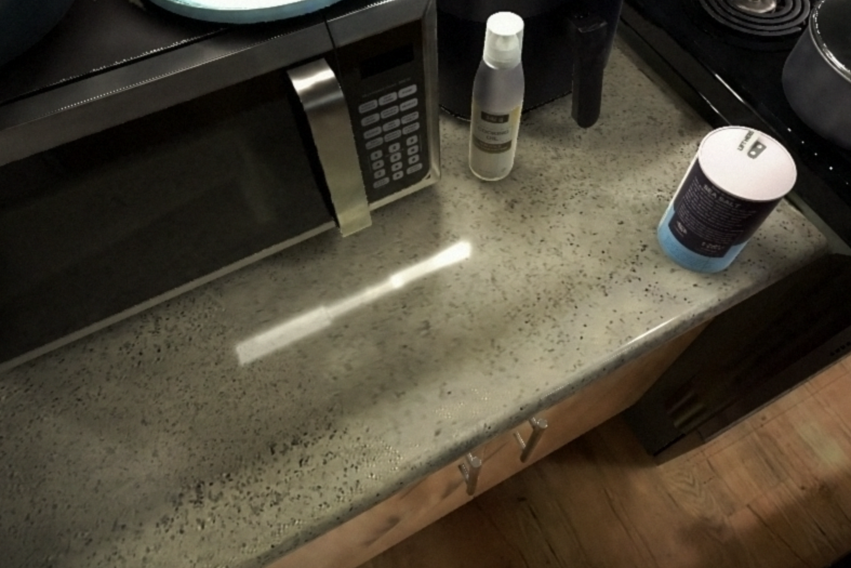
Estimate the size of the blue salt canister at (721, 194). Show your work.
Physical size ≈ 15.7 cm
Opposite edges: (670, 258), (769, 136)
Apparent size = sqrt((769 - 670)^2 + (258 - 136)^2) = 157 px
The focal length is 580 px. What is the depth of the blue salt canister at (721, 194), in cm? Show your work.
Depth = focal length * physical size / apparent size = 580 * 15.7 / 157 = 58.0 cm
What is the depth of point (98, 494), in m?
0.50
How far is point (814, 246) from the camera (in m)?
0.64
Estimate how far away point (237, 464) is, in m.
0.52
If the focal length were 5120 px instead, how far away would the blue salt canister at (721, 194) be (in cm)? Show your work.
Depth = focal length * physical size / apparent size = 5120 * 15.7 / 157 = 512.0 cm
